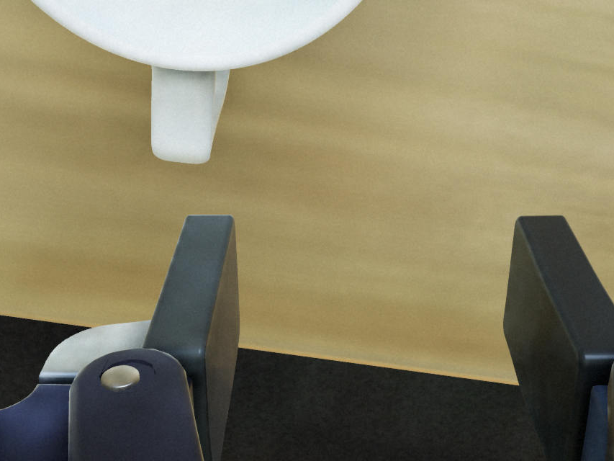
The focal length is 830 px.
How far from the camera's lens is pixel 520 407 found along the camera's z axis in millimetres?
1381

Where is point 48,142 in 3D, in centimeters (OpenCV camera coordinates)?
(-9.2, -3.2, 30.1)

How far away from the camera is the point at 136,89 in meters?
0.289

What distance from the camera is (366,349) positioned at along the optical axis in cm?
35.2

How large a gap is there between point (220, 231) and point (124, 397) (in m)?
0.040

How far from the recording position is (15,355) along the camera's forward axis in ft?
4.347

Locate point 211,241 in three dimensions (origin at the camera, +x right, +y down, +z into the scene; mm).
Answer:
(-13, 2, 116)

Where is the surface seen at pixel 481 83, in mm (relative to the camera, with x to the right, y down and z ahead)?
(60, -51, 287)

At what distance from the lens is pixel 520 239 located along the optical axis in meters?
0.122

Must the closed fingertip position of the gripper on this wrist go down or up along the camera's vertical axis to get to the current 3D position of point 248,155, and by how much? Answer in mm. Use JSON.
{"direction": "up", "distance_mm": 32}

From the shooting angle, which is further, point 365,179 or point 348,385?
point 348,385

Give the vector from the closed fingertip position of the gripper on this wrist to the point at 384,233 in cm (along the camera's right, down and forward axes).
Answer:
(1.9, -0.5, 18.8)

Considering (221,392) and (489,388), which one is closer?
(221,392)

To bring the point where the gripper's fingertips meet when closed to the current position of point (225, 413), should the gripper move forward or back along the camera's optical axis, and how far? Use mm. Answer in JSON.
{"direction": "back", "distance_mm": 19}

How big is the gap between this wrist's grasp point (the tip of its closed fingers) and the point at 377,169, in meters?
0.176

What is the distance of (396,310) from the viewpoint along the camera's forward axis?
34.1 cm

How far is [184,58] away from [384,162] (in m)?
0.129

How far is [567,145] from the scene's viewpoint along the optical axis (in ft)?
0.983

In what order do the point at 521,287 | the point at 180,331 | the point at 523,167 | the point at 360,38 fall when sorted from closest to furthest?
the point at 180,331
the point at 521,287
the point at 360,38
the point at 523,167

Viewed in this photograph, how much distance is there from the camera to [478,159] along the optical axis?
30.3 centimetres

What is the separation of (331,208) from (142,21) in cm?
13.6

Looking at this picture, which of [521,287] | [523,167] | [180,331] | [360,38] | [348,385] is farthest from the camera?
[348,385]

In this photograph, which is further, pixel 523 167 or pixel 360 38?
pixel 523 167

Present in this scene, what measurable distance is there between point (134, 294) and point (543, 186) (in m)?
0.165

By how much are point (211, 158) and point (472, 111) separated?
0.095 m

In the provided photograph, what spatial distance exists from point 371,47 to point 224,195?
78mm

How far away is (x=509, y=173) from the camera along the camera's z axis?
30.6cm
